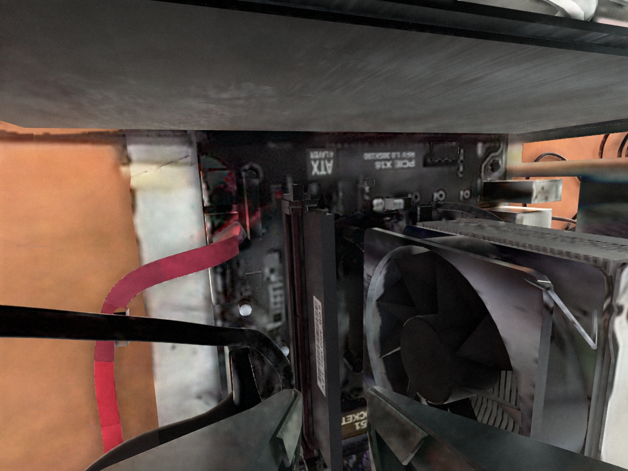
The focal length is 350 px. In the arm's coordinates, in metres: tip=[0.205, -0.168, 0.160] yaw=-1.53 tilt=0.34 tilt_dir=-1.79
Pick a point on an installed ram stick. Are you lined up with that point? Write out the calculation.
Installed ram stick: pixel (326, 376)
Where the gripper would land: (280, 322)
Error right in the picture ≈ 0.014 m
Error up in the picture ≈ -0.016 m
Picture right, in the arm's axes = (cos(yaw), sin(yaw)) = (cos(-1.53), sin(-1.53)) = (0.041, -0.999)
Picture up, in the arm's axes = (-sin(yaw), cos(yaw)) = (0.999, 0.041)
Move = error right * picture right + error up * picture up = 0.014 * (0.041, -0.999) + (-0.016) * (0.999, 0.041) = (-0.015, -0.015) m
Target = tip + move = (0.205, -0.168) + (-0.015, -0.015) = (0.190, -0.183) m
Distance to move = sqrt((-0.015)^2 + (-0.015)^2) = 0.021 m
Lined up (within 0.02 m)? 0.021 >= 0.02, so no
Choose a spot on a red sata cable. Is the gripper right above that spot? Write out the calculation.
Red sata cable: pixel (203, 261)
Where the gripper would land: (280, 322)
Error right in the picture ≈ -0.038 m
Error up in the picture ≈ 0.047 m
Picture right, in the arm's axes = (cos(yaw), sin(yaw)) = (cos(-1.53), sin(-1.53)) = (0.041, -0.999)
Picture up, in the arm's axes = (-sin(yaw), cos(yaw)) = (0.999, 0.041)
Move = error right * picture right + error up * picture up = -0.038 * (0.041, -0.999) + 0.047 * (0.999, 0.041) = (0.045, 0.040) m
Target = tip + move = (0.205, -0.168) + (0.045, 0.040) = (0.250, -0.128) m
Distance to move = sqrt(0.045^2 + 0.040^2) = 0.060 m
Lined up (within 0.02 m)? 0.060 >= 0.02, so no
